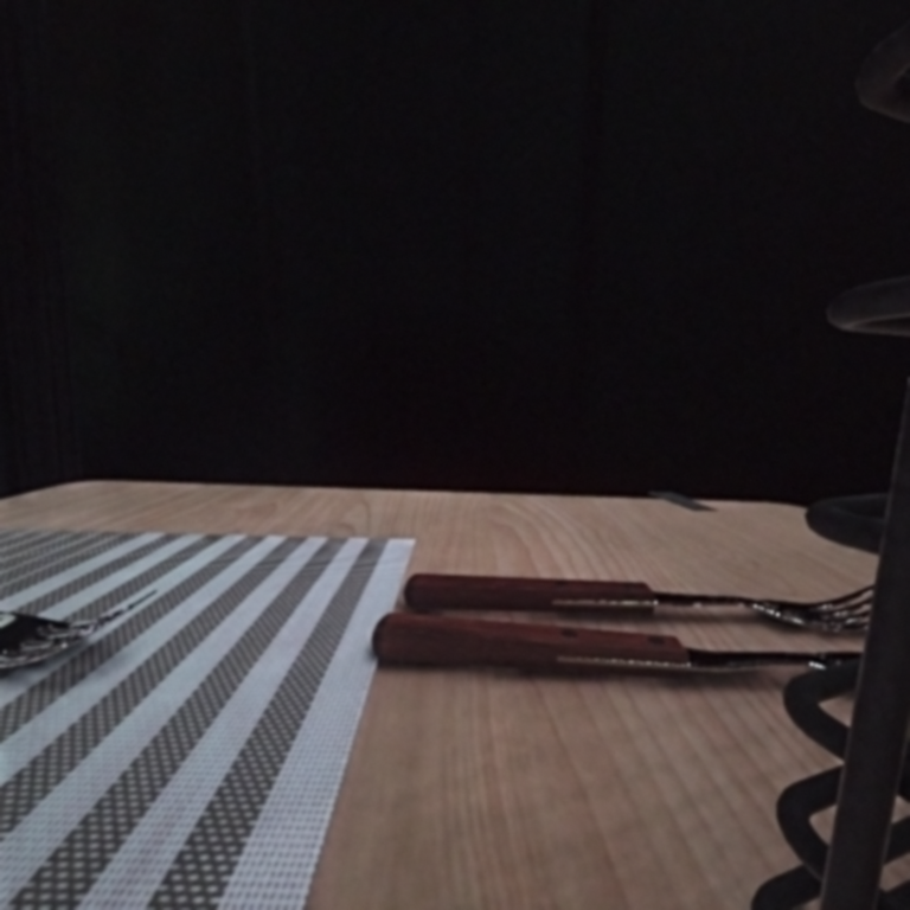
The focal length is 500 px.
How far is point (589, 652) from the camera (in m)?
0.15
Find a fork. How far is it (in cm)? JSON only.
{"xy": [12, 625], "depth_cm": 15.9}
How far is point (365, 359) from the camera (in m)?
1.20
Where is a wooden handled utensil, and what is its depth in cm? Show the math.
Position in the image: (516, 653)
Edge pixels: (614, 675), (617, 631)
Span in the image = √((617 - 614)² + (675 - 631)²) = 44 px
Physical span ≈ 1.3 cm
Depth = focal length · physical span / span in the image = 500 · 1.3 / 44 = 14.8 cm
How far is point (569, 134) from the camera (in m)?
1.14
